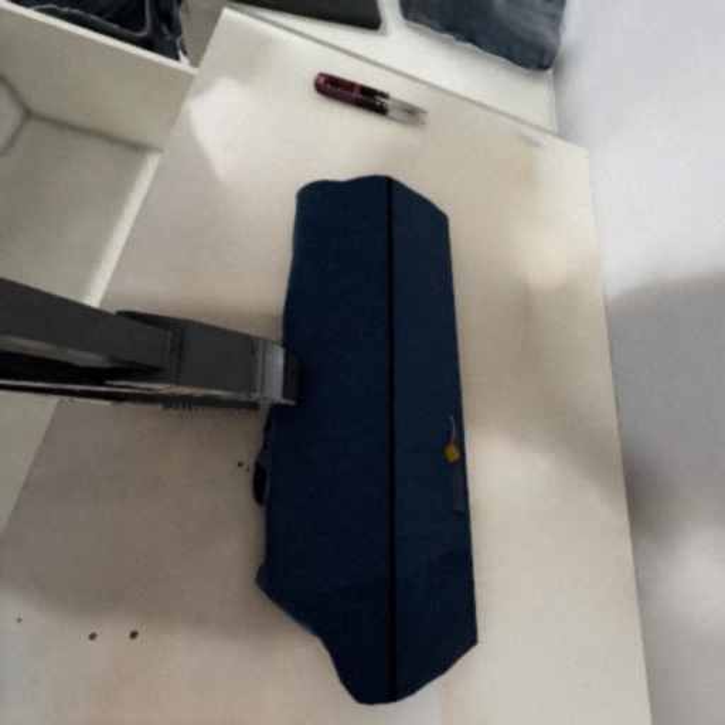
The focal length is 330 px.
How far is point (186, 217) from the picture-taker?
0.26 metres

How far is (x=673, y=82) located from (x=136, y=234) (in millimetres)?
532

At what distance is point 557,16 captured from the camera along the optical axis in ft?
1.74

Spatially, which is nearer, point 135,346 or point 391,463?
point 135,346

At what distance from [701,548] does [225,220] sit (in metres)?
0.44

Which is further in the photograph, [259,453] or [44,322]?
[259,453]

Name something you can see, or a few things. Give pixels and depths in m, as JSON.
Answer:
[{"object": "dark denim jeans", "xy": [384, 245], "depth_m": 0.222}, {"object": "dark red thread snips", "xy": [357, 89], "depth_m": 0.334}]

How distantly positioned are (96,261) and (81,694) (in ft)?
1.36

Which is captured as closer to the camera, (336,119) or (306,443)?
(306,443)

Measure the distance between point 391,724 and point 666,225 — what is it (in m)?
0.46

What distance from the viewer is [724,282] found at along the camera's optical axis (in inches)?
10.62

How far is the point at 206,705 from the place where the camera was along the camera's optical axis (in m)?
0.18

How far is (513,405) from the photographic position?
0.945ft

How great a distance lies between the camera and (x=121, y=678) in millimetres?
179

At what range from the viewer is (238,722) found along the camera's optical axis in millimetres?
186

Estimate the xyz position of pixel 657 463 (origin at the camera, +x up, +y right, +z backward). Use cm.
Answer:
(-8.8, 25.6, -29.1)

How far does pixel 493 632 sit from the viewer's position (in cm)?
23.3

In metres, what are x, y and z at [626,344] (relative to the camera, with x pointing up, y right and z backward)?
(0.018, 0.267, -0.339)
